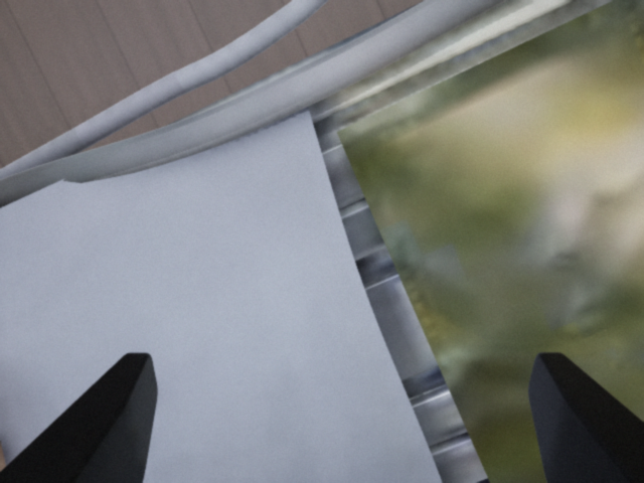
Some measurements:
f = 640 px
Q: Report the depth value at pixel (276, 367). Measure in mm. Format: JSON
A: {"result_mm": 196}
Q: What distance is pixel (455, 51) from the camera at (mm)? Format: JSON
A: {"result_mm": 179}
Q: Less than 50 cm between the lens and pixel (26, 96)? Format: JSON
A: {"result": false}
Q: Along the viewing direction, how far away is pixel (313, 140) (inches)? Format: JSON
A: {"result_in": 7.2}
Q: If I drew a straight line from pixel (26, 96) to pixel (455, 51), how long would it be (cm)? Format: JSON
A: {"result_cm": 91.0}
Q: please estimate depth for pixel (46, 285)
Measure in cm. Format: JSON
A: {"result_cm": 19.2}
